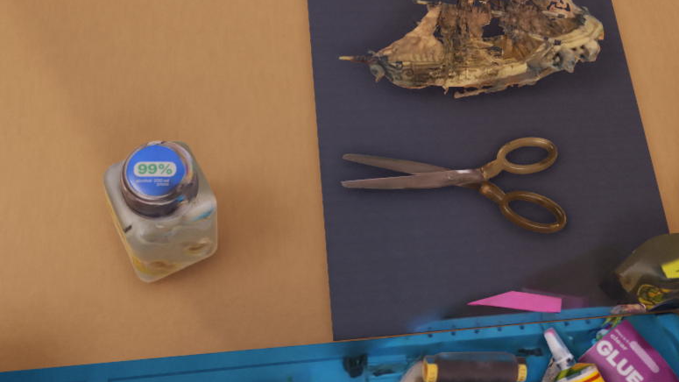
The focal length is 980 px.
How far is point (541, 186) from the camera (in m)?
0.687
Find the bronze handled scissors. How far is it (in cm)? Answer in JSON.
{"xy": [431, 177], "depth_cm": 66.5}
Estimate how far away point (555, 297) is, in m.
0.645
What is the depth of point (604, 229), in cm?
67.9
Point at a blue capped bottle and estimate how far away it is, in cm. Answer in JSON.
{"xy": [195, 244], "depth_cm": 58.6}
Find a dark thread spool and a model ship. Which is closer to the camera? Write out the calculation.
Dark thread spool: pixel (491, 366), depth ≈ 59.7 cm
Model ship: pixel (569, 42), depth ≈ 68.8 cm
Depths: 59.7 < 68.8
Closer to the camera: dark thread spool
